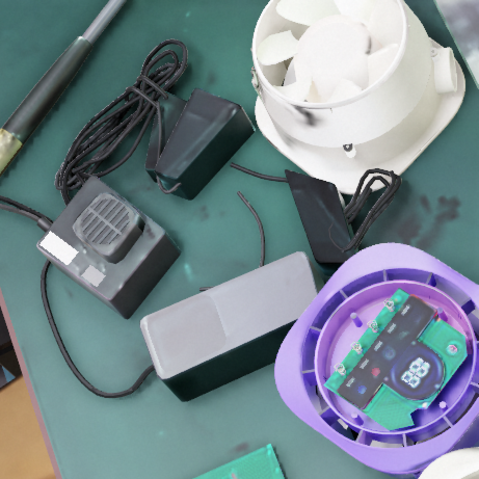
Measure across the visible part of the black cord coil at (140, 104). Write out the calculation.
True size ≈ 14.7 cm
Endpoints: (61, 193), (188, 51)
Size in pixels = √((188 − 61)² + (193 − 51)²) = 191 px
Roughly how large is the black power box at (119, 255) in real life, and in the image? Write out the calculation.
True size ≈ 9.0 cm
Endpoints: (62, 211), (156, 284)
Size in pixels = √((156 − 62)² + (284 − 211)²) = 119 px
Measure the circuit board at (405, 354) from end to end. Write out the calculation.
True size ≈ 8.2 cm
Endpoints: (362, 412), (437, 313)
Size in pixels = √((437 − 362)² + (412 − 313)²) = 124 px
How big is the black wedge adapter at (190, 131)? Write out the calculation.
True size ≈ 8.2 cm
Endpoints: (150, 176), (222, 97)
Size in pixels = √((222 − 150)² + (176 − 97)²) = 107 px
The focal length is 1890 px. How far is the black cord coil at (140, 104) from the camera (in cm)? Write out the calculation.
Distance from the camera = focal length × true size / size in pixels = 1890 × 14.7 / 191 = 145.5 cm
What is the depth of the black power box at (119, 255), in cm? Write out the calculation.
Distance from the camera = focal length × true size / size in pixels = 1890 × 9.0 / 119 = 142.9 cm
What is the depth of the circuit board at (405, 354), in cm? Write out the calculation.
Distance from the camera = focal length × true size / size in pixels = 1890 × 8.2 / 124 = 125.0 cm
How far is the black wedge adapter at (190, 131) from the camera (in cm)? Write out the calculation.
Distance from the camera = focal length × true size / size in pixels = 1890 × 8.2 / 107 = 144.8 cm
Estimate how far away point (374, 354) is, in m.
1.241
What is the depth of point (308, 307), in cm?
127.0
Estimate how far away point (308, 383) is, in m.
1.267
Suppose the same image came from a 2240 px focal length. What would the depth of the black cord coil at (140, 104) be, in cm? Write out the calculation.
Distance from the camera = focal length × true size / size in pixels = 2240 × 14.7 / 191 = 172.4 cm
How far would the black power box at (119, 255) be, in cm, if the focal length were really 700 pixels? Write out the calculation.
Distance from the camera = focal length × true size / size in pixels = 700 × 9.0 / 119 = 52.9 cm
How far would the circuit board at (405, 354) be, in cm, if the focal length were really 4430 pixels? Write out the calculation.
Distance from the camera = focal length × true size / size in pixels = 4430 × 8.2 / 124 = 293.0 cm
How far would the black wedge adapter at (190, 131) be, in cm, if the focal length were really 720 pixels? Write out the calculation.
Distance from the camera = focal length × true size / size in pixels = 720 × 8.2 / 107 = 55.2 cm
